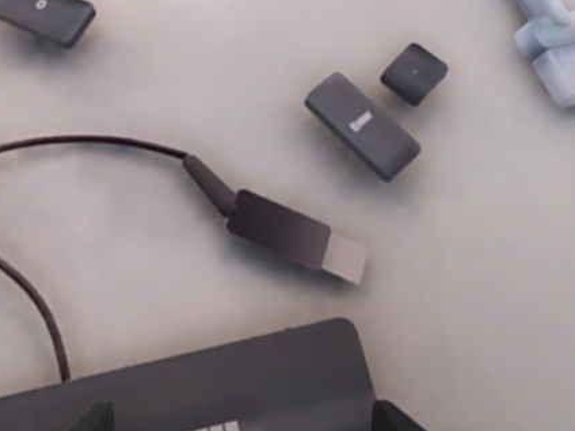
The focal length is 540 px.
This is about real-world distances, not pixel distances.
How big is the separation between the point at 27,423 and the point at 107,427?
0.046 m

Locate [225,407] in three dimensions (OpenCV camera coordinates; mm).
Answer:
(-16, 44, 141)

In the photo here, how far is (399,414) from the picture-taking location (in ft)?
0.342

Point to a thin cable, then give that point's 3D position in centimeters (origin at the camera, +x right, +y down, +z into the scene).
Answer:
(64, 366), at (-6.1, 3.8, 15.0)

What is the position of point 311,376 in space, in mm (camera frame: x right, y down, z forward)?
(4, 37, 146)

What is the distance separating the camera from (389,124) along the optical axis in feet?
0.568

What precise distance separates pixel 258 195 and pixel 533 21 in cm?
11.9

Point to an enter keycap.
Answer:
(358, 125)

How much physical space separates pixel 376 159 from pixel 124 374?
0.093m

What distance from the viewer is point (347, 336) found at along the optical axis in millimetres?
148

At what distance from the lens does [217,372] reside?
0.468 feet

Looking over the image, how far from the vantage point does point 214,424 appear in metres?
0.140

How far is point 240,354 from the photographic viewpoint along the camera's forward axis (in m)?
0.144

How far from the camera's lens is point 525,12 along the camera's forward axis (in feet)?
0.659

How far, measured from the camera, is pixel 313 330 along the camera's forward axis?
148 millimetres
